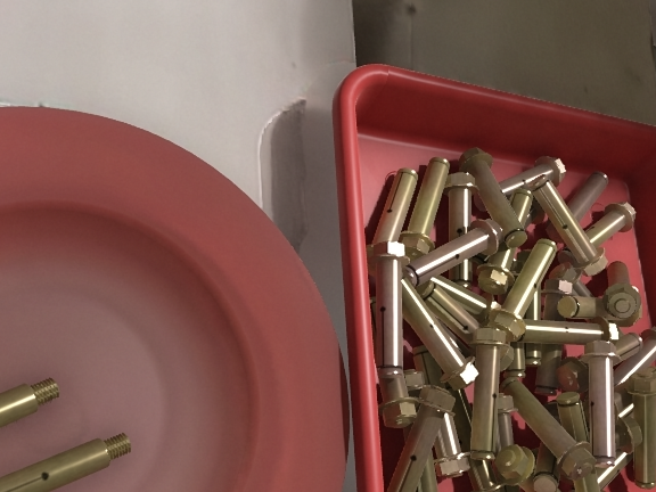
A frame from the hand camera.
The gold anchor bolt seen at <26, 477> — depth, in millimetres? 288
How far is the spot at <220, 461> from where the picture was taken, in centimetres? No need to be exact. 32
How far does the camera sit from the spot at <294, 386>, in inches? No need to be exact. 13
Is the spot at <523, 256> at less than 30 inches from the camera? Yep
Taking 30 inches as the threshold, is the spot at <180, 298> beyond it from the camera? Nope
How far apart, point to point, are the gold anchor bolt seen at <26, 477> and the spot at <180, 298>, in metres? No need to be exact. 0.09
